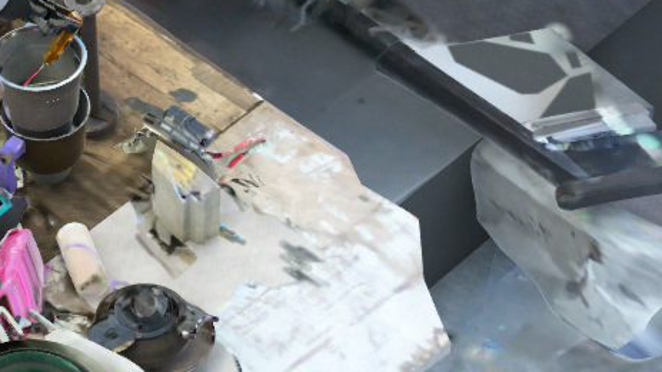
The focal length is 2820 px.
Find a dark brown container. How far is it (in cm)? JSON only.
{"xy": [52, 165], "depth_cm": 439.8}
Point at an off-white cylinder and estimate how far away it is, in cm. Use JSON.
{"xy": [87, 263], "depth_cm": 430.2}
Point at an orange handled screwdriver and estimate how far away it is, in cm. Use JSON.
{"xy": [63, 39], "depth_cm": 430.0}
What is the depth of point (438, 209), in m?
5.677
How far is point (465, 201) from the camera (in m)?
5.757
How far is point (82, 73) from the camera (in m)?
4.335
